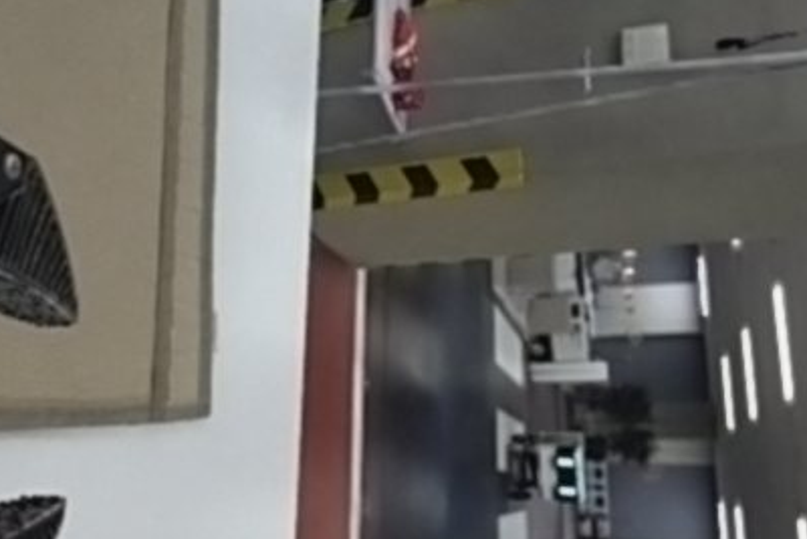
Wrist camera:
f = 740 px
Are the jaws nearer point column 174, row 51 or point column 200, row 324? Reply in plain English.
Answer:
Point column 200, row 324.
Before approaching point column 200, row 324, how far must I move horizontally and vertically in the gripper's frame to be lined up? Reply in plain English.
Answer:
It's 3.8 cm left and 5.8 cm up in the gripper's frame.
